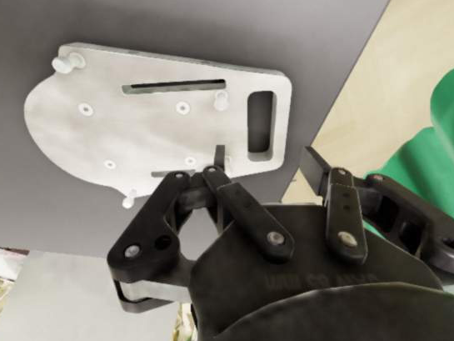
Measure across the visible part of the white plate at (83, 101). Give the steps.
True size ~ 27.9 cm
Edges: (24, 113), (284, 150)
Size in pixels = sqrt((284 - 24)**2 + (150 - 113)**2) = 263 px
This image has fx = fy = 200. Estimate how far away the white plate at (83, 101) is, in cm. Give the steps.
Depth = focal length * true size / size in pixels = 200 * 27.9 / 263 = 21.2 cm
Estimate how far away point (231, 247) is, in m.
0.074
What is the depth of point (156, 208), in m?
0.089
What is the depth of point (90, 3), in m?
0.178
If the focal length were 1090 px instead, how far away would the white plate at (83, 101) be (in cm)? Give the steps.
Depth = focal length * true size / size in pixels = 1090 * 27.9 / 263 = 115.6 cm
